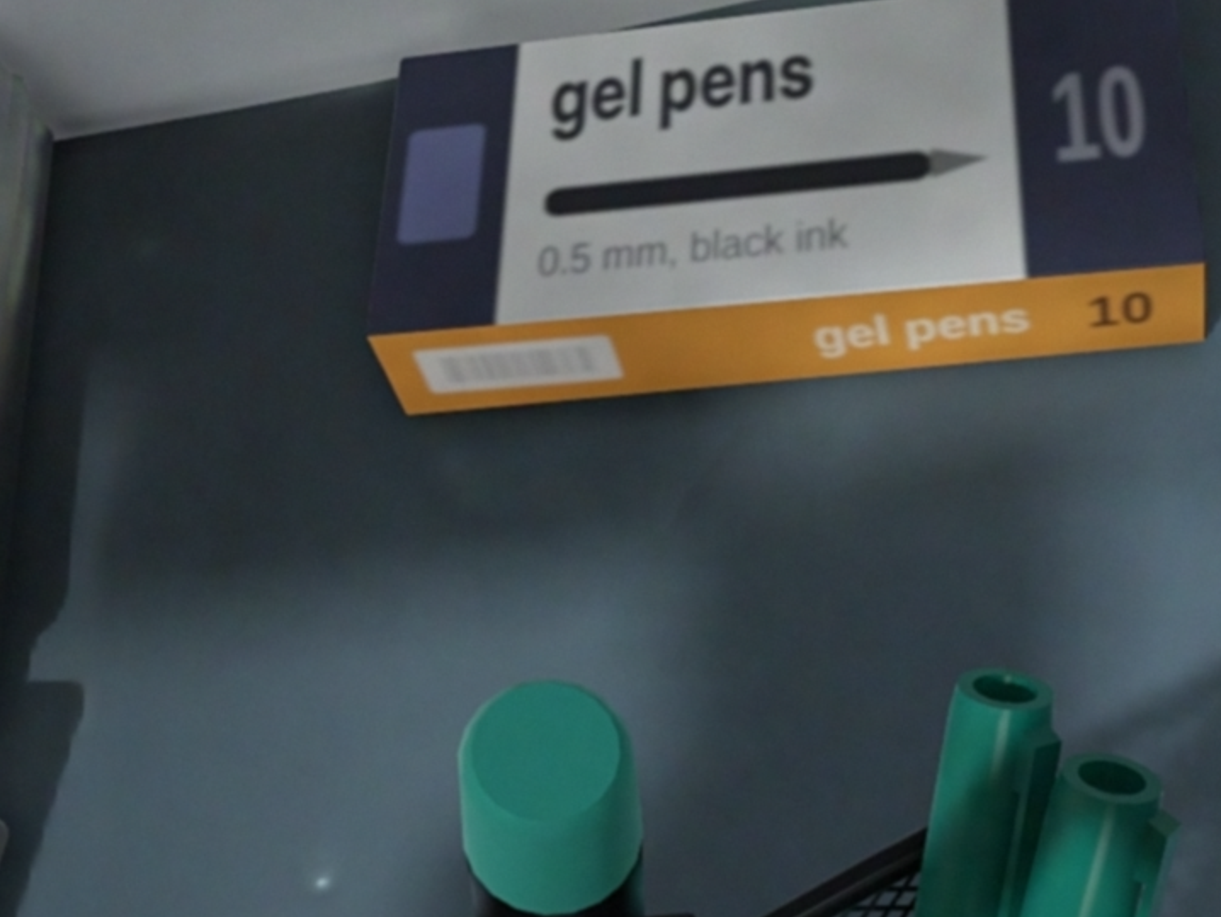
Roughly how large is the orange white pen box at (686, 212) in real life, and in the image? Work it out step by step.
Actual size ≈ 15.9 cm
Opposite edges: (376, 251), (1193, 151)
Size in pixels = √((1193 − 376)² + (251 − 151)²) = 823 px
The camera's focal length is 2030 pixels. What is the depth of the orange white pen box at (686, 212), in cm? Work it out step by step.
Distance = focal length × actual size / size in pixels = 2030 × 15.9 / 823 = 39.2 cm
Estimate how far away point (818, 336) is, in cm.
38.6
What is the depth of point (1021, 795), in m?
0.220
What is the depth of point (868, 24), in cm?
40.4
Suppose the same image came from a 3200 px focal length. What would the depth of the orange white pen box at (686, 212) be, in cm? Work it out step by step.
Distance = focal length × actual size / size in pixels = 3200 × 15.9 / 823 = 61.8 cm
